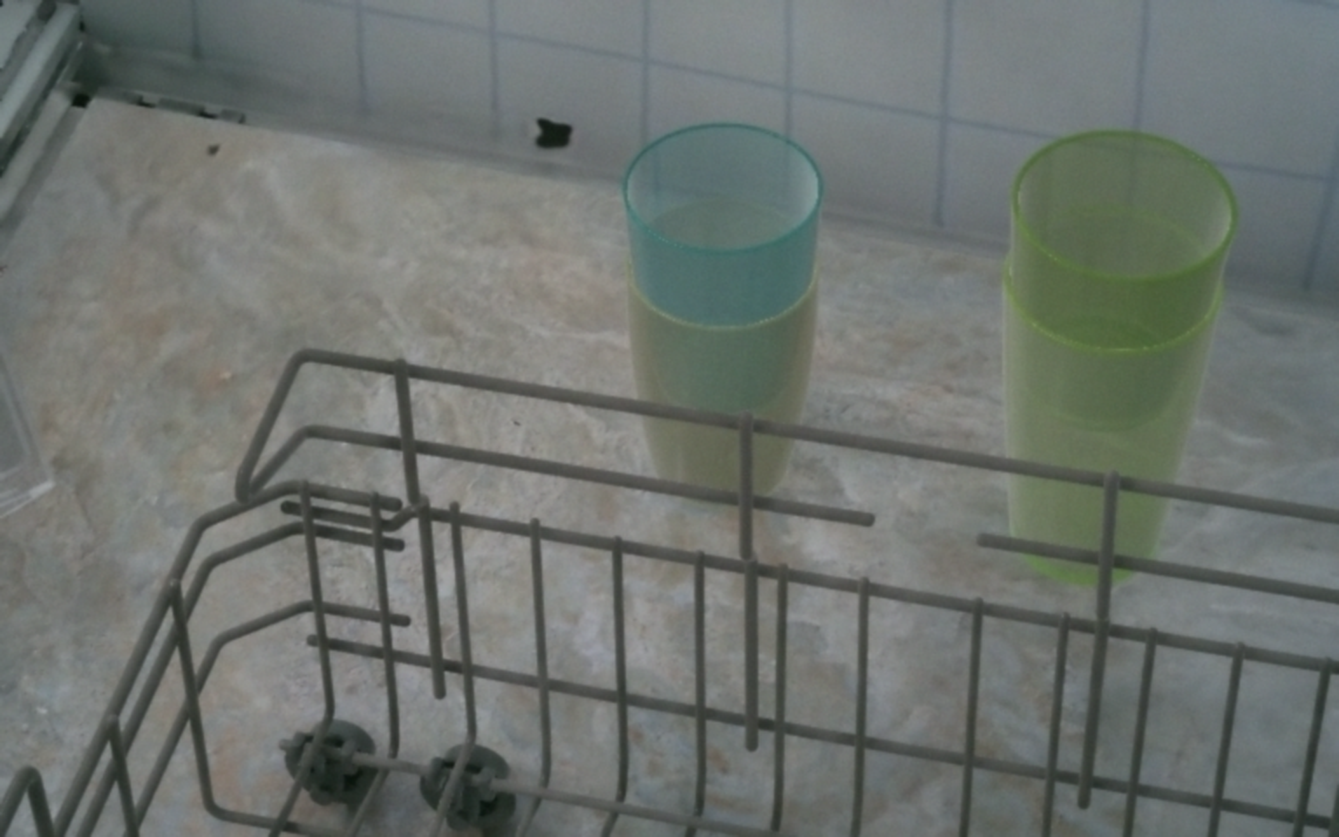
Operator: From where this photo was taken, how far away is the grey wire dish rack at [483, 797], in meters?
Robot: 1.38 m
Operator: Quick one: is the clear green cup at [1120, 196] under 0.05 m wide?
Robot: nope
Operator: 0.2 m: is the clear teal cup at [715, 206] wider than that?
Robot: nope
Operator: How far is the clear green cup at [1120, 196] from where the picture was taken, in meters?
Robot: 1.44 m
